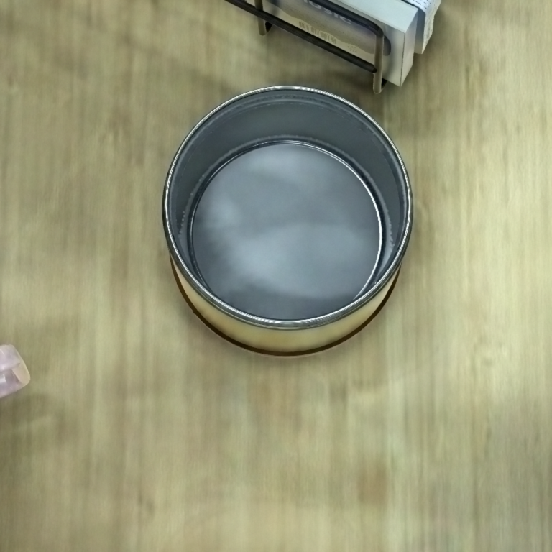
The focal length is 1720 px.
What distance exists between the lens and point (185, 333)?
2.811ft

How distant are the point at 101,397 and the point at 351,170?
16.7 centimetres

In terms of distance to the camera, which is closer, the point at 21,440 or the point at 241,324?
the point at 241,324

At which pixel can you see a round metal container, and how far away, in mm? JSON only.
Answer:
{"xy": [294, 280], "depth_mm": 835}

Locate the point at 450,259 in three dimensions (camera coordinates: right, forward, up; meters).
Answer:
(0.088, 0.866, 0.008)

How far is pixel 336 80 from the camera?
88.6 centimetres

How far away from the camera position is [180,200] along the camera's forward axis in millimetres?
813

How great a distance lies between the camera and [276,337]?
79.6 cm

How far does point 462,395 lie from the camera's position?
2.790 ft

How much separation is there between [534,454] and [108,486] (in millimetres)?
210

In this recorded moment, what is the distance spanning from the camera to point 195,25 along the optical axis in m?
0.892

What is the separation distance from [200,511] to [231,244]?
13.1 cm

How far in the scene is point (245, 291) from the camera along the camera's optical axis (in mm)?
834

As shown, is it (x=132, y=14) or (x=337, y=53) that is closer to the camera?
(x=337, y=53)

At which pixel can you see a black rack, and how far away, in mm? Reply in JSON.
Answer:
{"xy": [350, 57], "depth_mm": 834}

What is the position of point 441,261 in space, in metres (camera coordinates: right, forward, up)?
(0.084, 0.865, 0.007)

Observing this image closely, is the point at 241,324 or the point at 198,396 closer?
the point at 241,324

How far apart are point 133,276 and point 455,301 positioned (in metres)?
0.162

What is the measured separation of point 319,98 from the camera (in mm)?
800
